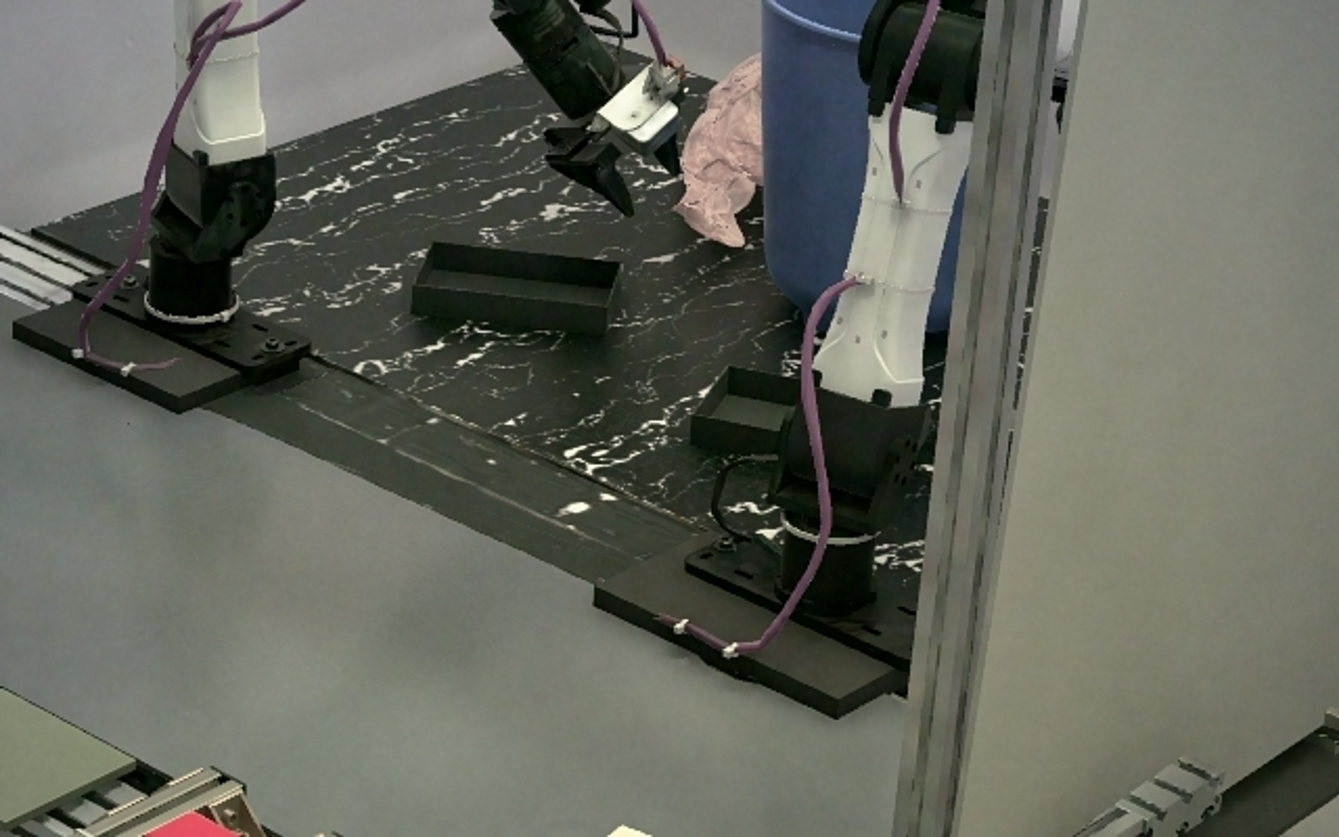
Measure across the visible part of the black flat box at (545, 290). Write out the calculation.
Real size ≈ 16.4 cm
Edge pixels: (414, 276), (616, 299)
Size in pixels = sqrt((616 - 414)^2 + (299 - 276)^2) = 203 px
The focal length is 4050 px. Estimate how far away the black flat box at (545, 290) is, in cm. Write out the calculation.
Depth = focal length * real size / size in pixels = 4050 * 16.4 / 203 = 327.2 cm
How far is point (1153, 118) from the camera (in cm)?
230.0
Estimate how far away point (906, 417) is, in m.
2.685
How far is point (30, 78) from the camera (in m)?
3.300
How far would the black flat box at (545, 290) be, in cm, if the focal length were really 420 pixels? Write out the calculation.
Depth = focal length * real size / size in pixels = 420 * 16.4 / 203 = 33.9 cm
